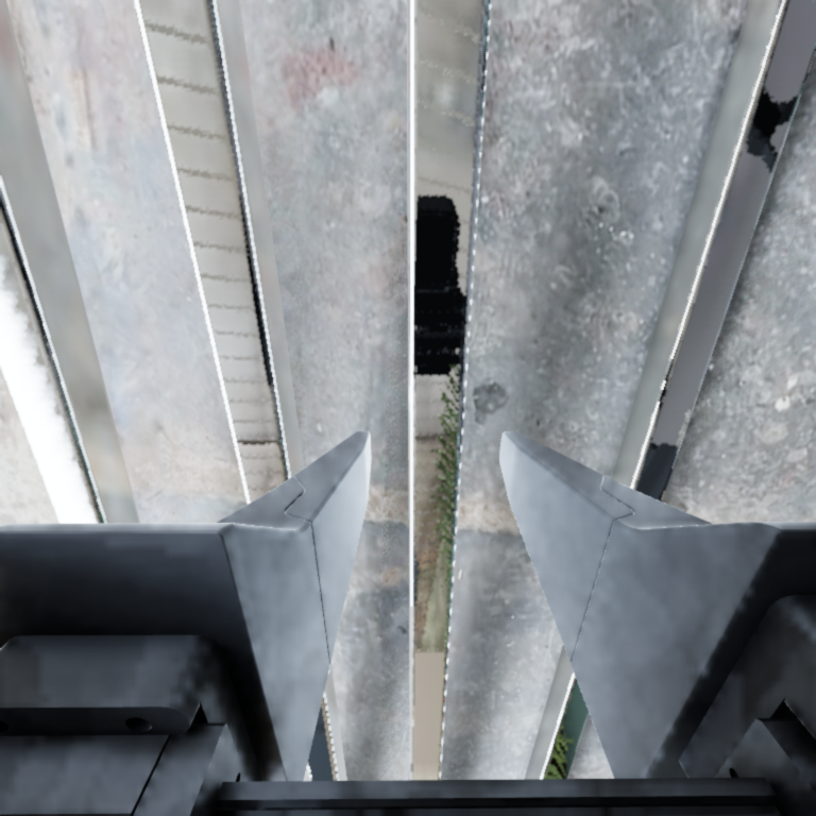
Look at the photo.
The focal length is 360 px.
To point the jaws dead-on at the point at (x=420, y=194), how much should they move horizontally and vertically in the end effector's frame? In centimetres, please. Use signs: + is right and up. -0.5, +7.1
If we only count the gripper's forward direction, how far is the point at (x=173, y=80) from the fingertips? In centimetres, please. 2.9
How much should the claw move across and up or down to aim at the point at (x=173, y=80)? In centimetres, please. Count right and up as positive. -7.2, +9.8
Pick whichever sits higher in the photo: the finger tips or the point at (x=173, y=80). the point at (x=173, y=80)
